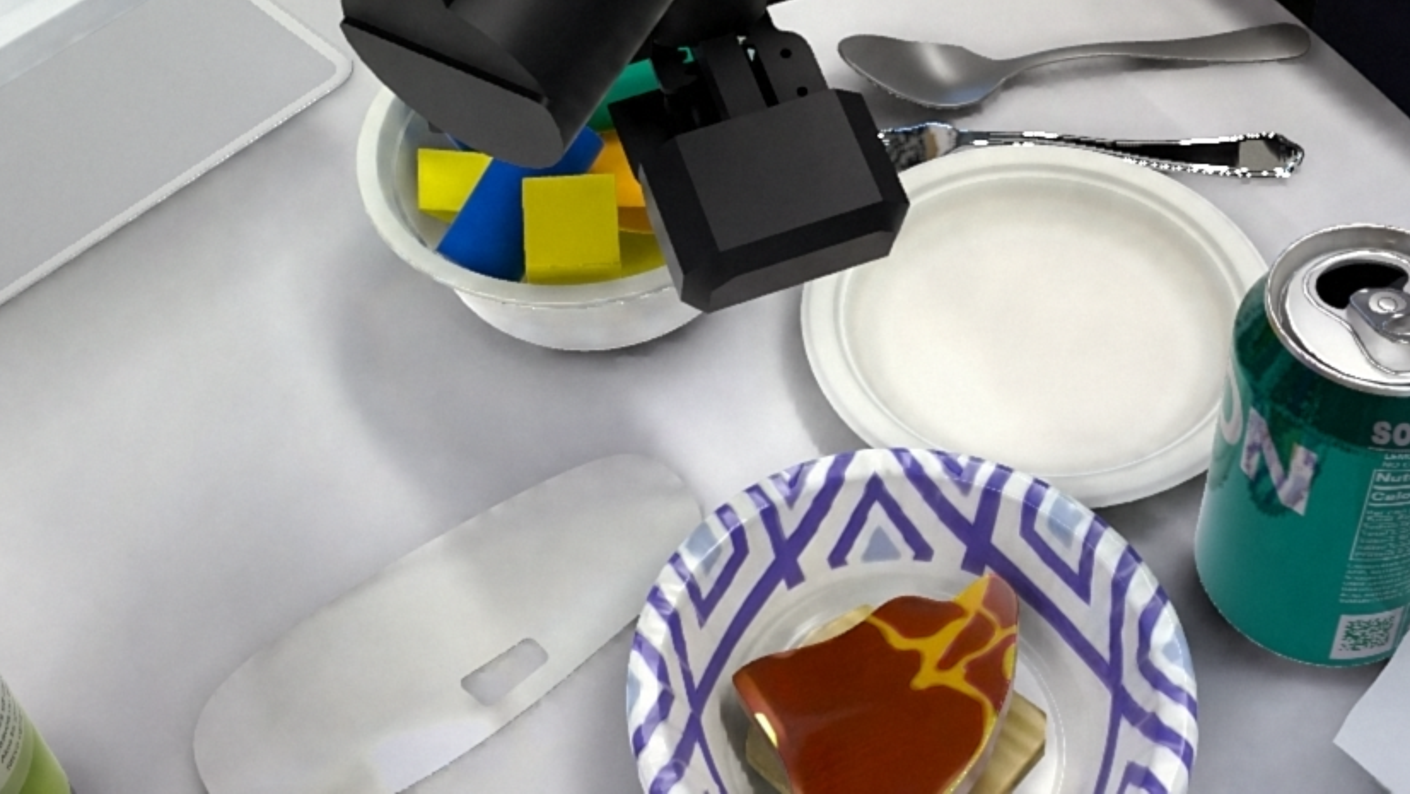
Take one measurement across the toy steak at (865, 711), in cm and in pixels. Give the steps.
True size ≈ 7.0 cm
Endpoints: (763, 738), (1015, 673)
Size in pixels = sqrt((1015 - 763)^2 + (738 - 673)^2) = 260 px
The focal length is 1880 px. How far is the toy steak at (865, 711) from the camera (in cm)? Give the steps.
Distance from the camera = focal length * true size / size in pixels = 1880 * 7.0 / 260 = 50.6 cm
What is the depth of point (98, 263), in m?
0.697
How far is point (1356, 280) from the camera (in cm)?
50.0
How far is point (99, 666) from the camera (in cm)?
57.3
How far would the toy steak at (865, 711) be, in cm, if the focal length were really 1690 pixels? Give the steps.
Distance from the camera = focal length * true size / size in pixels = 1690 * 7.0 / 260 = 45.5 cm
